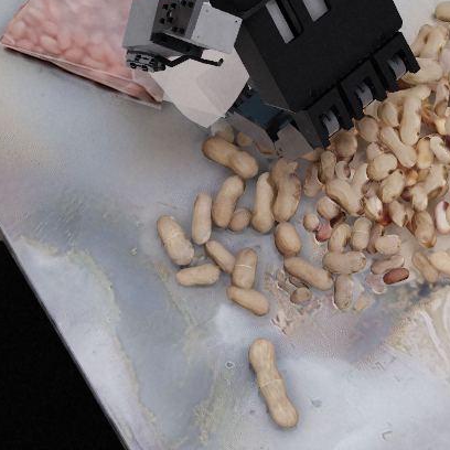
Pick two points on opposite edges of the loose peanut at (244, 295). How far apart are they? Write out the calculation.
Physical size ≈ 3.3 cm
Opposite edges: (228, 286), (268, 310)
Size in pixels = √((268 − 228)² + (310 − 286)²) = 47 px
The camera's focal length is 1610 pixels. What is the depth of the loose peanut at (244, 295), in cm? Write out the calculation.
Distance from the camera = focal length × physical size ÷ size in pixels = 1610 × 3.3 ÷ 47 = 113.0 cm
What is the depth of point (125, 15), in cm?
117.4
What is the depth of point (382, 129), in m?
1.14
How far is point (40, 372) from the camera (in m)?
1.51
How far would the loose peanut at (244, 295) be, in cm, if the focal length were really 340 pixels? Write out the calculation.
Distance from the camera = focal length × physical size ÷ size in pixels = 340 × 3.3 ÷ 47 = 23.9 cm
